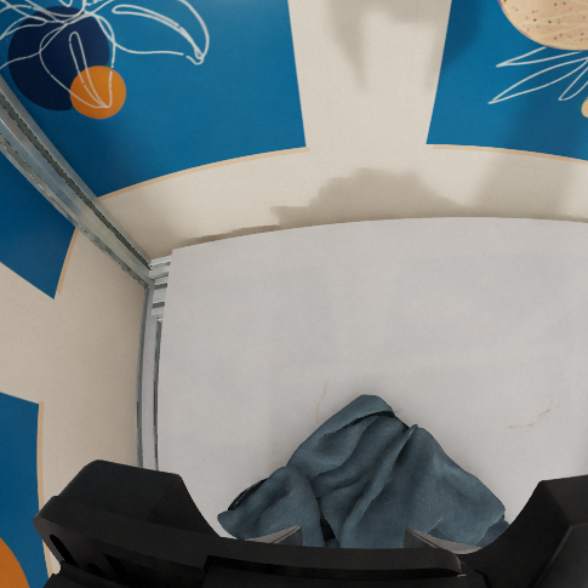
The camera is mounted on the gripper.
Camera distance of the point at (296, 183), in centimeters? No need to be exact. 41 centimeters
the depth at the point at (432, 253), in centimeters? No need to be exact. 42 centimeters
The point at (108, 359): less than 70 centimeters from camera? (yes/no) Yes
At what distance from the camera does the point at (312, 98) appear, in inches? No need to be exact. 12 inches
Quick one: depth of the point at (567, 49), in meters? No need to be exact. 0.20 meters
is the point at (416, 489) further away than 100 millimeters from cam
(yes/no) Yes
